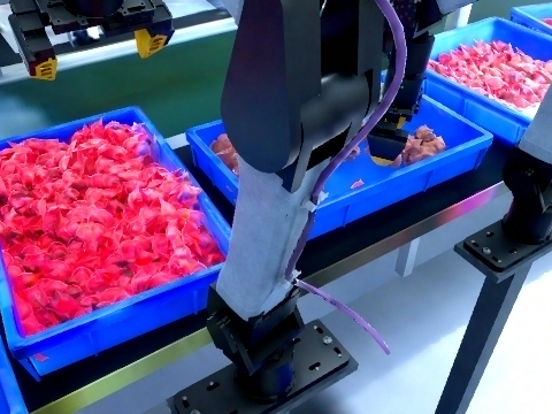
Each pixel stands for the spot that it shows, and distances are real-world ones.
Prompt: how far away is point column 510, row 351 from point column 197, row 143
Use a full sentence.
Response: The estimated distance from point column 510, row 351 to point column 197, row 143 is 1.18 m.

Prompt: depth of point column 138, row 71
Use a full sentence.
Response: Relative to the camera, point column 138, row 71 sits at a depth of 1.28 m.

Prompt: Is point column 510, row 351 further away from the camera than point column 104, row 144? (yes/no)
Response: Yes.

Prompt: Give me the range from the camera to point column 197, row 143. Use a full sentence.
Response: The camera is separated from point column 197, row 143 by 0.88 m.

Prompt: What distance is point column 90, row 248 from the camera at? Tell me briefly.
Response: Point column 90, row 248 is at a depth of 0.74 m.

